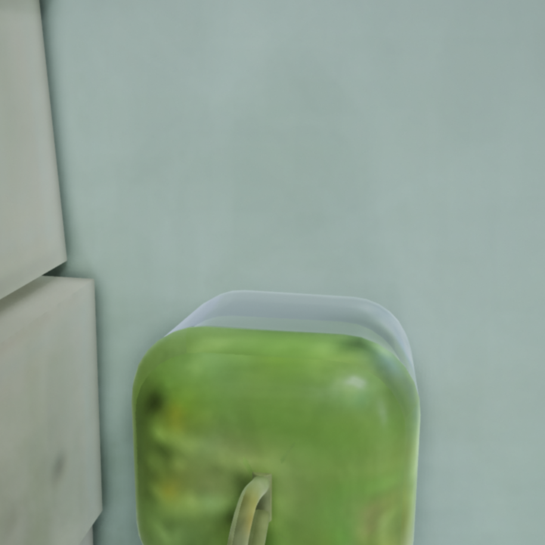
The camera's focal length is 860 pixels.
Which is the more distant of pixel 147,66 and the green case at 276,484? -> pixel 147,66
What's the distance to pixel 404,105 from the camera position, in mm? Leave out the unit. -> 156
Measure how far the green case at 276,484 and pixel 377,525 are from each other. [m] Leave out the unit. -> 0.016
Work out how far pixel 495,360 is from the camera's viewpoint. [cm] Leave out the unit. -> 16.4
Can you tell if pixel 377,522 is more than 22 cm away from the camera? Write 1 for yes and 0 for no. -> 0
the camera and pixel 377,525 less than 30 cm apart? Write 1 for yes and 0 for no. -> 1
